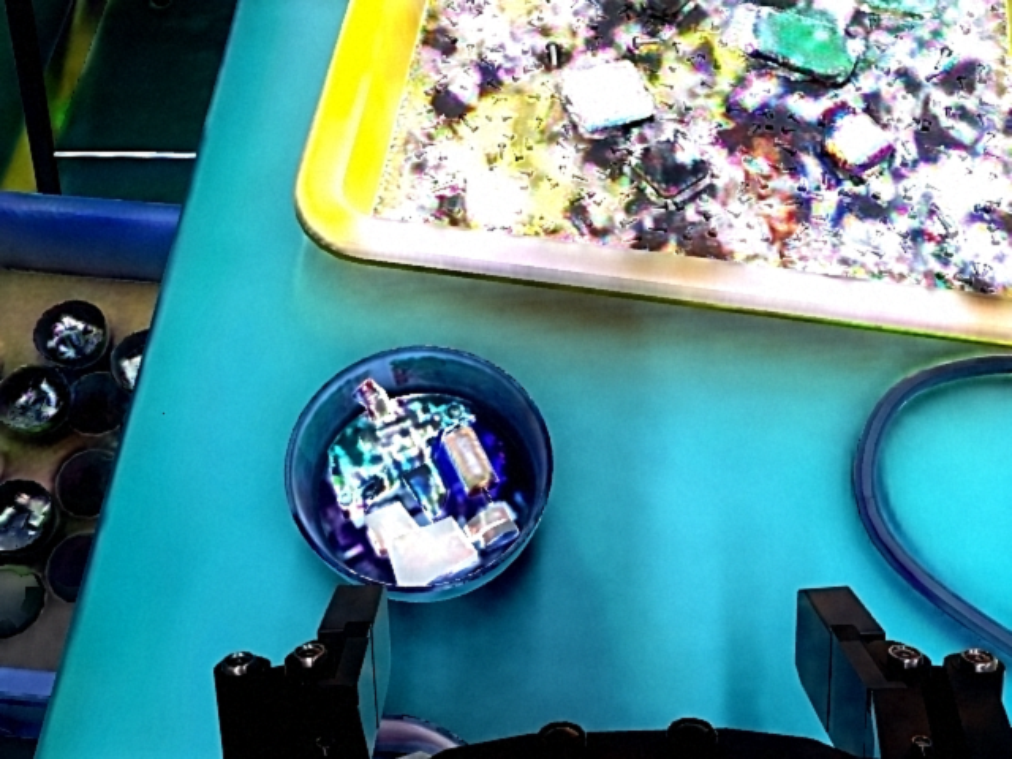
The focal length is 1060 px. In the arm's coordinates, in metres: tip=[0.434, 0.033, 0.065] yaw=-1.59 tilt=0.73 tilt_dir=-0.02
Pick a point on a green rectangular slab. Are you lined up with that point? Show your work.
Green rectangular slab: at (766, 43)
Spot straight below the gripper: (569, 709)
Error right in the picture ≈ 0.067 m
Error up in the picture ≈ 0.203 m
Picture right, in the arm's axes = (cos(yaw), sin(yaw)) = (cos(-1.59), sin(-1.59)) = (-0.019, -1.000)
Picture up, in the arm's axes = (-sin(yaw), cos(yaw)) = (1.000, -0.019)
Move = error right × picture right + error up × picture up = 0.067 × (-0.019, -1.000) + 0.203 × (1.000, -0.019) = (0.202, -0.071) m
New position = tip + move = (0.434, 0.033) + (0.202, -0.071) = (0.636, -0.038) m
Distance to move = √(0.202² + (-0.071)²) = 0.214 m
Lined up (within 0.02 m)? 0.214 ≥ 0.02, so no
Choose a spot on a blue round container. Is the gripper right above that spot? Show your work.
Blue round container: at (381, 457)
Spot straight below the gripper: (569, 709)
Error right in the picture ≈ -0.046 m
Error up in the picture ≈ 0.058 m
Picture right, in the arm's axes = (cos(yaw), sin(yaw)) = (cos(-1.59), sin(-1.59)) = (-0.019, -1.000)
Picture up, in the arm's axes = (-sin(yaw), cos(yaw)) = (1.000, -0.019)
Move = error right × picture right + error up × picture up = -0.046 × (-0.019, -1.000) + 0.058 × (1.000, -0.019) = (0.059, 0.045) m
New position = tip + move = (0.434, 0.033) + (0.059, 0.045) = (0.493, 0.078) m
Distance to move = √(0.059² + 0.045²) = 0.074 m
Lined up (within 0.02 m)? 0.074 ≥ 0.02, so no
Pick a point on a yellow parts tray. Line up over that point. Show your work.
Yellow parts tray: at (362, 51)
Spot straight below the gripper: (569, 709)
Error right in the picture ≈ -0.058 m
Error up in the picture ≈ 0.182 m
Picture right, in the arm's axes = (cos(yaw), sin(yaw)) = (cos(-1.59), sin(-1.59)) = (-0.019, -1.000)
Picture up, in the arm's axes = (-sin(yaw), cos(yaw)) = (1.000, -0.019)
Move = error right × picture right + error up × picture up = -0.058 × (-0.019, -1.000) + 0.182 × (1.000, -0.019) = (0.183, 0.055) m
New position = tip + move = (0.434, 0.033) + (0.183, 0.055) = (0.617, 0.088) m
Distance to move = √(0.183² + 0.055²) = 0.191 m
Lined up to begin with (within 0.02 m)? 0.191 ≥ 0.02, so no
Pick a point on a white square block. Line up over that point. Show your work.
White square block: at (619, 86)
Spot straight below the gripper: (569, 709)
Error right in the picture ≈ 0.020 m
Error up in the picture ≈ 0.182 m
Picture right, in the arm's axes = (cos(yaw), sin(yaw)) = (cos(-1.59), sin(-1.59)) = (-0.019, -1.000)
Picture up, in the arm's axes = (-sin(yaw), cos(yaw)) = (1.000, -0.019)
Move = error right × picture right + error up × picture up = 0.020 × (-0.019, -1.000) + 0.182 × (1.000, -0.019) = (0.182, -0.023) m
New position = tip + move = (0.434, 0.033) + (0.182, -0.023) = (0.616, 0.010) m
Distance to move = √(0.182² + (-0.023)²) = 0.183 m
Lined up to begin with (within 0.02 m)? 0.183 ≥ 0.02, so no
